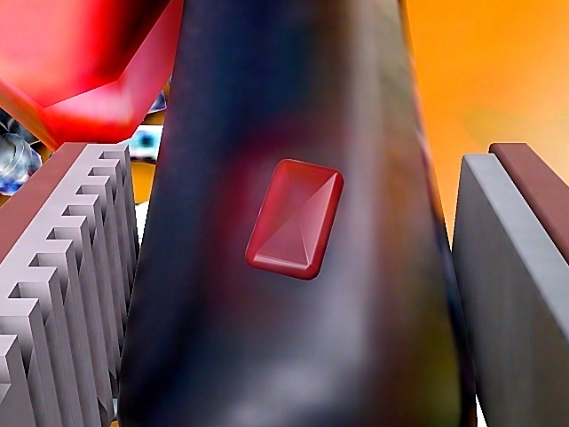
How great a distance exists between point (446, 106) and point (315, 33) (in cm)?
17.1

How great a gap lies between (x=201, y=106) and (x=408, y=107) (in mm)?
22

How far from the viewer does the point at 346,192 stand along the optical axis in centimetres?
7.0

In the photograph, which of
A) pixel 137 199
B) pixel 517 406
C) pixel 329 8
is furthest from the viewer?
pixel 137 199

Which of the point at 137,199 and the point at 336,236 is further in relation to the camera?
the point at 137,199

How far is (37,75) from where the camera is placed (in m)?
0.084

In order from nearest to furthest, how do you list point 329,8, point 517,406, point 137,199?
point 517,406 < point 329,8 < point 137,199

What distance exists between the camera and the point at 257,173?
0.232ft

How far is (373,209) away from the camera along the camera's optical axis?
69 mm

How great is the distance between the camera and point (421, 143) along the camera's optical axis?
0.077 m

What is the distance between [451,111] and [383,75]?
0.170m

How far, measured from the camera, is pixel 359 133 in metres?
0.073

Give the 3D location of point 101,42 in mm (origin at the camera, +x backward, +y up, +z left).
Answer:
(-87, 20, 21)

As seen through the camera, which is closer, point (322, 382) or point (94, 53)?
point (322, 382)

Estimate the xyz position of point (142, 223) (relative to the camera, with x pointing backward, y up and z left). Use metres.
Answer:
(-0.219, -0.003, 0.042)

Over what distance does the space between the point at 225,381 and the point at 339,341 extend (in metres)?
0.010

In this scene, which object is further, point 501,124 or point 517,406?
point 501,124

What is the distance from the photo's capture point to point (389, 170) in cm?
7.2

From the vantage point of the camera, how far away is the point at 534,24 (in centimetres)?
25.9

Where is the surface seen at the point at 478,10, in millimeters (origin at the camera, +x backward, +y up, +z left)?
(-263, 73, -70)

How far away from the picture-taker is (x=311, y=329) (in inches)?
2.49

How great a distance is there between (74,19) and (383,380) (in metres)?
0.057
